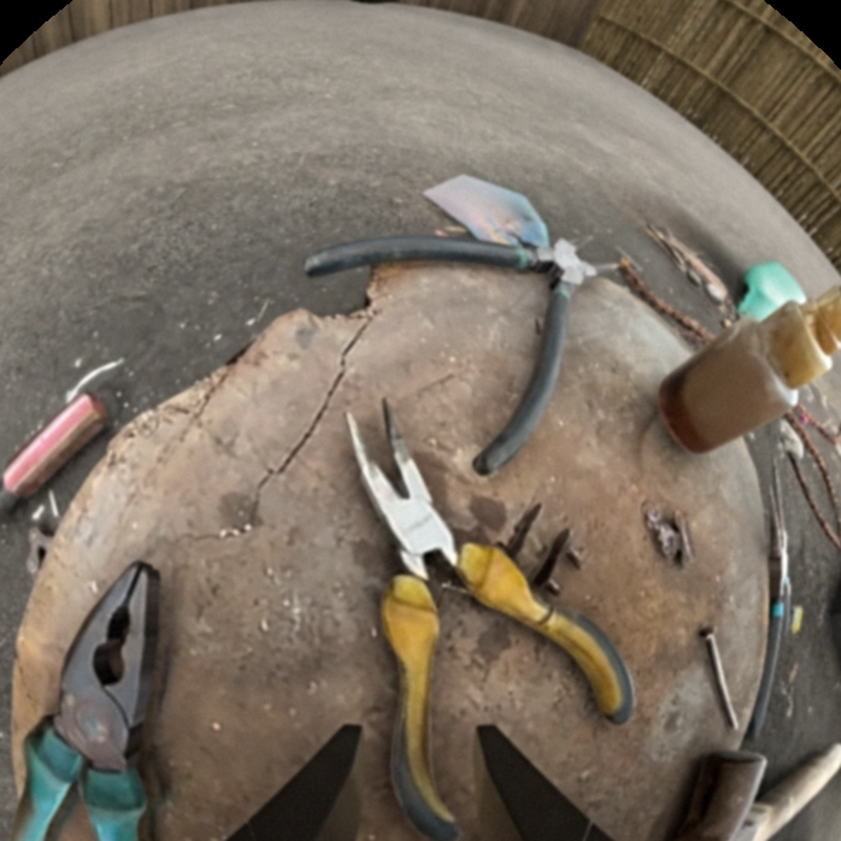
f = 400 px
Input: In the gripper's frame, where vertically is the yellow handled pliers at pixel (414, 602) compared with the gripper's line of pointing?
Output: 1 in up.
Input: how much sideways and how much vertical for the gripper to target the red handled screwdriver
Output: 6 in to the left, then 3 in up.
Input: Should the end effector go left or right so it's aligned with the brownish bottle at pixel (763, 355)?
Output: Right.
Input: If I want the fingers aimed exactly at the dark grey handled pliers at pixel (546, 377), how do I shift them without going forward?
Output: 2 in to the right, then 3 in up.
